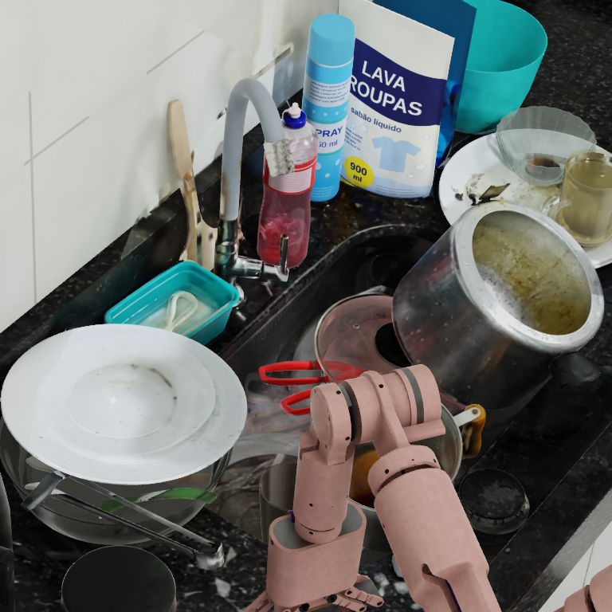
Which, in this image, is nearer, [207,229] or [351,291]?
[207,229]

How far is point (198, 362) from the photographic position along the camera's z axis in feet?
7.248

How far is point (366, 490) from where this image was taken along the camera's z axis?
225.5 centimetres

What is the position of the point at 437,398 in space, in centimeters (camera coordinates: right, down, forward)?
(11.1, 7.9, 174.6)

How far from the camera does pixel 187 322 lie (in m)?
2.325

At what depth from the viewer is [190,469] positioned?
81.41 inches

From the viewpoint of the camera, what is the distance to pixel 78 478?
2094 mm

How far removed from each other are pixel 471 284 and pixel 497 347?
0.076 meters

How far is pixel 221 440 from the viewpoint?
6.926ft

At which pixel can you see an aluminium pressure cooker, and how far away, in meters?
[520, 326], 2.229 meters

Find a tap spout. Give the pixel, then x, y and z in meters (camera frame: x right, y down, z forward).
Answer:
[276,167], at (-0.029, -0.140, 2.080)

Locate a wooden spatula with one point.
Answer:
(204, 247)

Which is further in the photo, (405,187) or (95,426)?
(405,187)

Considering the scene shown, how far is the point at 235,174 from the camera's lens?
88.48 inches

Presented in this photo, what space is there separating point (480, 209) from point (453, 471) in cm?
31.5

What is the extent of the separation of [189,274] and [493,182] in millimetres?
437

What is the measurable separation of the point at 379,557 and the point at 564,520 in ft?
0.841

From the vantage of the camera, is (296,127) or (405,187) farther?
(405,187)

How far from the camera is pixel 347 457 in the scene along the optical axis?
176.2cm

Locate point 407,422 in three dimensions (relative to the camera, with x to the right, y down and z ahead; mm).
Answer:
(86, 99, 1747)
